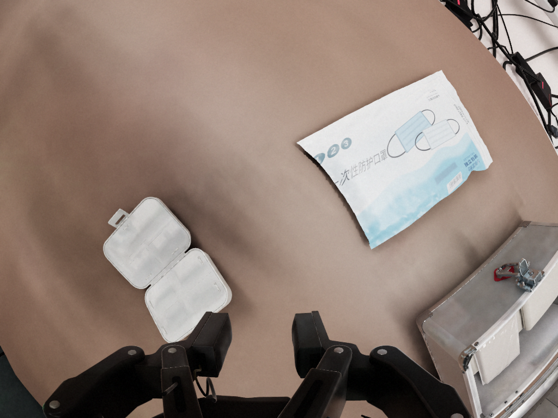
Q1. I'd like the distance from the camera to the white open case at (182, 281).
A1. 0.281 meters

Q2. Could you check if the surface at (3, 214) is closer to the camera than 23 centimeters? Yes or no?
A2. No

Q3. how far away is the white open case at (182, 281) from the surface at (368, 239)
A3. 0.217 meters

